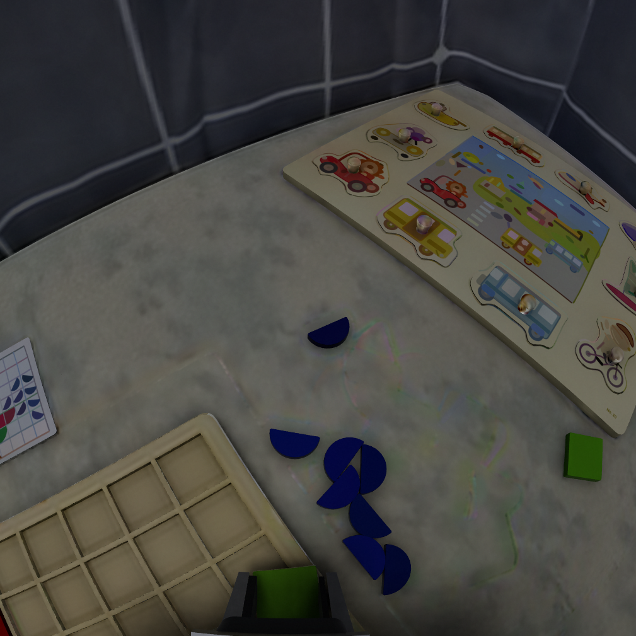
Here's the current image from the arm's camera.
<question>How far is the hen pattern card at (11, 398) from where the picture was taken? A rough figure will do. Answer in a sentence.</question>
<answer>From the look of it, the hen pattern card at (11, 398) is 20 centimetres from the camera.</answer>
<question>From where the camera stands, is the blue half disc at (324, 335) or the wooden vehicle puzzle board at (473, 198) closer? Answer in a sentence.</question>
<answer>Depth-wise, of the blue half disc at (324, 335) and the wooden vehicle puzzle board at (473, 198), the nearer is the blue half disc.</answer>
<question>Please report the distance between the lens and point (488, 501). A rough figure will do. Tell me briefly.</question>
<answer>Point (488, 501) is at a depth of 19 centimetres.</answer>
<question>farther from camera: point (561, 570) than point (560, 452)? Write 1 for yes and 0 for no.</question>
<answer>0</answer>
<question>As seen in the photo, which lies farther from the camera: point (210, 474) or point (332, 219)? Answer in a sentence.</question>
<answer>Out of point (210, 474) and point (332, 219), the one further from the camera is point (332, 219).</answer>
<question>How far off is point (266, 406) from whoever took this picture? A rough figure will do. Tell me briefly.</question>
<answer>The z-distance from the camera to point (266, 406) is 21 centimetres.</answer>
<question>What distance is point (458, 369) from the camera at? A rough figure will do. Tell me briefly.</question>
<answer>The range from the camera to point (458, 369) is 22 centimetres.</answer>
